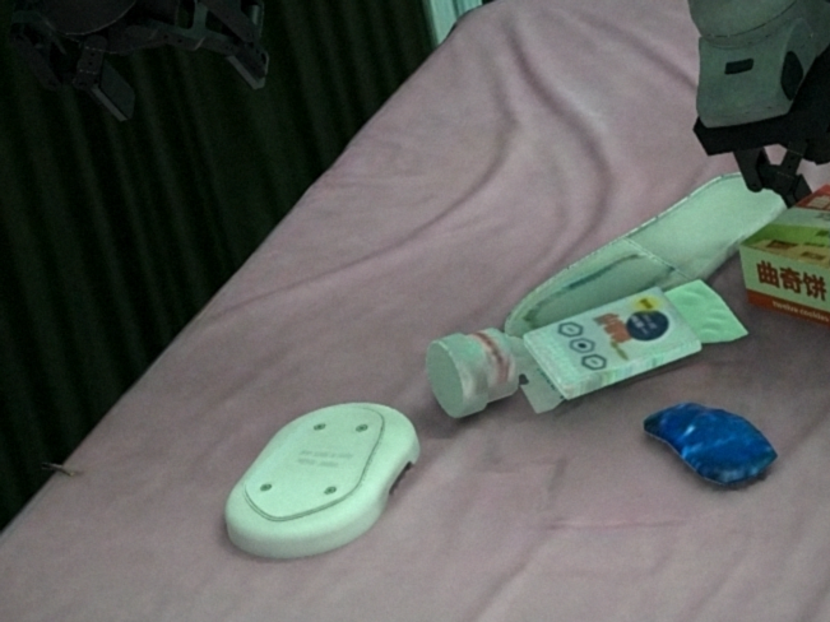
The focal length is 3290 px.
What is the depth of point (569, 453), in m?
2.196
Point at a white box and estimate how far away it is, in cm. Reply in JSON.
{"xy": [584, 368], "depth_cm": 226.1}
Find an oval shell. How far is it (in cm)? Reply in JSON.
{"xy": [283, 530], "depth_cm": 214.4}
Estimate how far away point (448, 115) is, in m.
2.681
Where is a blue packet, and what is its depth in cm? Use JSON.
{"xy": [726, 433], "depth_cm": 214.2}
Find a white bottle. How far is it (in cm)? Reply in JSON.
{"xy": [500, 356], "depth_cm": 224.4}
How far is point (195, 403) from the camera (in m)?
2.350
